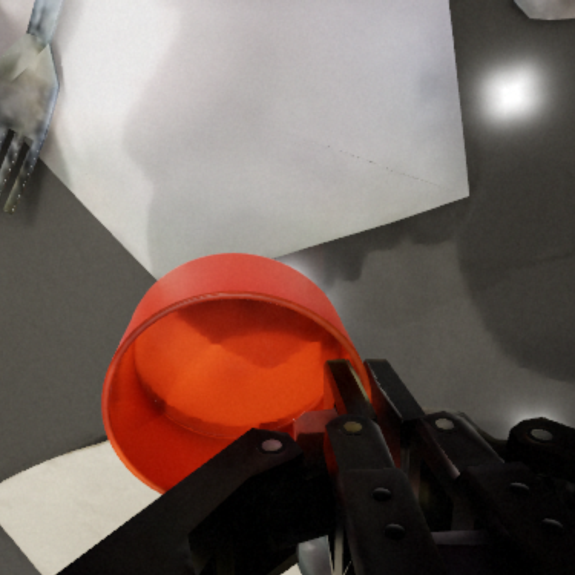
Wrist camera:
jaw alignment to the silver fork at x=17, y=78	111 millimetres to the left; 89 millimetres up
